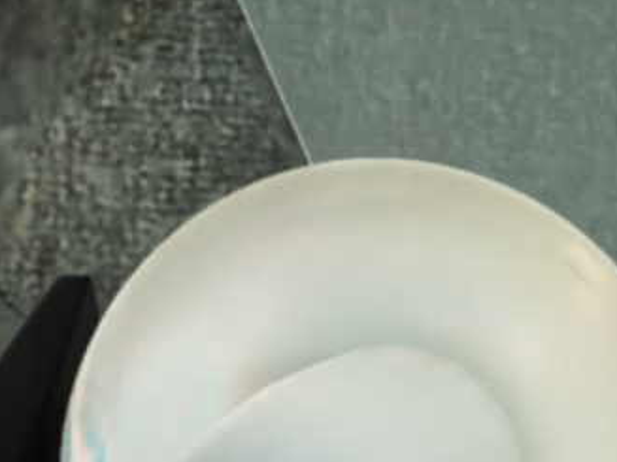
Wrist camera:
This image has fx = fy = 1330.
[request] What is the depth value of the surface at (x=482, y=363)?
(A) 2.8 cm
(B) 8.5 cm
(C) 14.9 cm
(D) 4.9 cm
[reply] B
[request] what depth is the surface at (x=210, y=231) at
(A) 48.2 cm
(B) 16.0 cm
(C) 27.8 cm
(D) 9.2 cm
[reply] D
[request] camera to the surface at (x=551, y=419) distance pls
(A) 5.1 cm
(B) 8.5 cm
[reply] B
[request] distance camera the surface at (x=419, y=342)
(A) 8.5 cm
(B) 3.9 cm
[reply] A
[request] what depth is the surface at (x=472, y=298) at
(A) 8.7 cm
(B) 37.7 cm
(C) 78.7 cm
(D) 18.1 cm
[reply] A
